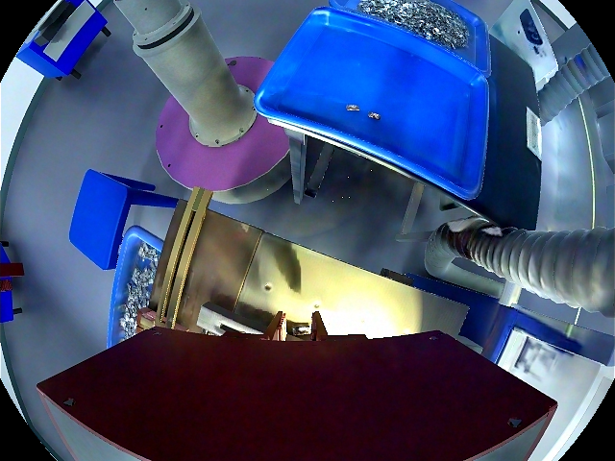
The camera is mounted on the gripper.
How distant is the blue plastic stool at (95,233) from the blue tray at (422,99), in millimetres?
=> about 915 millimetres
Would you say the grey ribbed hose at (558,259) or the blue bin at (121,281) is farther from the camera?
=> the blue bin
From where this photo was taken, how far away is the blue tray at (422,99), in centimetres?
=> about 29.2 centimetres
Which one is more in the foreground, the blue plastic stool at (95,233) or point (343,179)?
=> the blue plastic stool at (95,233)
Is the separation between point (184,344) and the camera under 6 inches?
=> yes
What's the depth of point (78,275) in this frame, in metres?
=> about 0.993 metres
